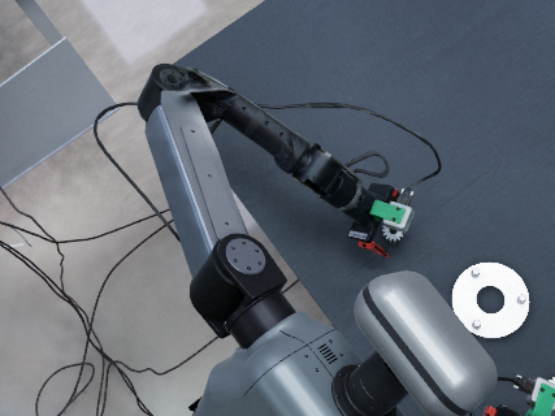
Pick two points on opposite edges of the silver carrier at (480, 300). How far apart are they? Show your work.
Physical size ≈ 13.6 cm
Edge pixels: (452, 300), (529, 300)
Apparent size = 529 - 452 = 77 px
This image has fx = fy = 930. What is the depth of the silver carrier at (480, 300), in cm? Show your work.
Depth = focal length * physical size / apparent size = 930 * 13.6 / 77 = 164.3 cm
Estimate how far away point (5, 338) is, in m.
2.68
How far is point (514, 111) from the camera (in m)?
1.79
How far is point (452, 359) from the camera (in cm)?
102.8
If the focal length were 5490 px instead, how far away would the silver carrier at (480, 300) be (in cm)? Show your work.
Depth = focal length * physical size / apparent size = 5490 * 13.6 / 77 = 969.7 cm
